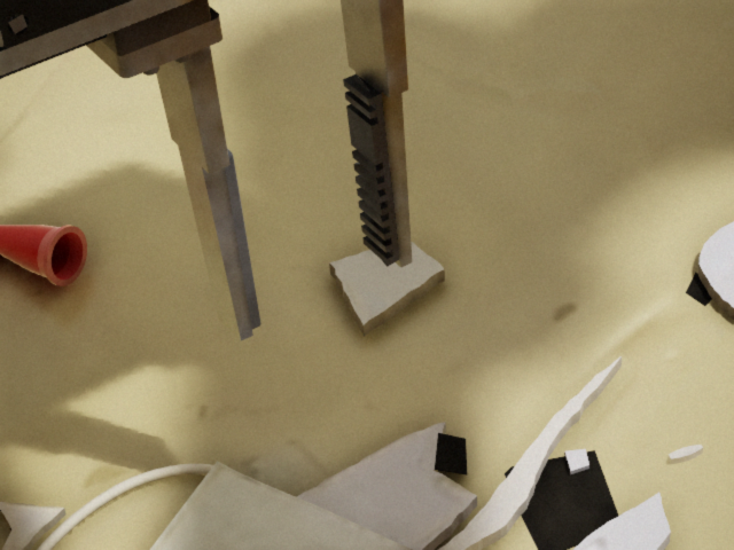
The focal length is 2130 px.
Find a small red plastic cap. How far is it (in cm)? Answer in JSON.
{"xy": [36, 256], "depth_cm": 63.7}
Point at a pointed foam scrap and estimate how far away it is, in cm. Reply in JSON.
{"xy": [21, 526], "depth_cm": 57.7}
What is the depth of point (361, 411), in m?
0.60
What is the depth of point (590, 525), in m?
0.57
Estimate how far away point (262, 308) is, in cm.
63.5
